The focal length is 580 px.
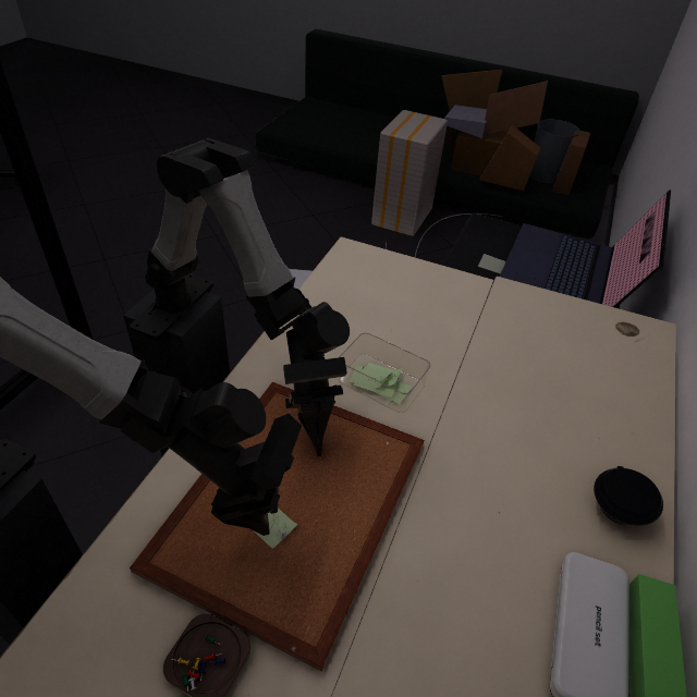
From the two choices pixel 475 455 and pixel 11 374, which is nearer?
pixel 475 455

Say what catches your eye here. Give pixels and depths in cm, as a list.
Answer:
- clear box (396, 357): 111.8 cm
- white case (601, 608): 78.6 cm
- brown tray (239, 643): 74.6 cm
- black round zip case (621, 486): 90.2 cm

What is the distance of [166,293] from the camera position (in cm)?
113.5

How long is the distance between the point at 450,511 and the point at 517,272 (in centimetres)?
93.4

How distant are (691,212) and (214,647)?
4.856 ft

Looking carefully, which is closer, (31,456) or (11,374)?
(31,456)

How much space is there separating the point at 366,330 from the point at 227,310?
4.329 feet

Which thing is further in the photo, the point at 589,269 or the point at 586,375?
the point at 589,269

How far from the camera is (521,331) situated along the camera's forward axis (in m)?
1.242

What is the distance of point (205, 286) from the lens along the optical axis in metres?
1.233

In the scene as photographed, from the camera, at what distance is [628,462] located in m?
1.005

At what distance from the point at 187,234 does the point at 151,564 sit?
53.1 centimetres

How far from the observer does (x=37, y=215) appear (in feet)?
5.375

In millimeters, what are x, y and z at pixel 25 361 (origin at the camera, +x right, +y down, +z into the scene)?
(-336, 13, 603)

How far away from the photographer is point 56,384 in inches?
24.63

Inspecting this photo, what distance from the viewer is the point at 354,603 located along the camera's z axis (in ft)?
2.635

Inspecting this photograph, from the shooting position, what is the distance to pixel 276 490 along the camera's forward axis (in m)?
0.787

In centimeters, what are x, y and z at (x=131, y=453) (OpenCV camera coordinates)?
(-70.3, 34.0, 187.5)
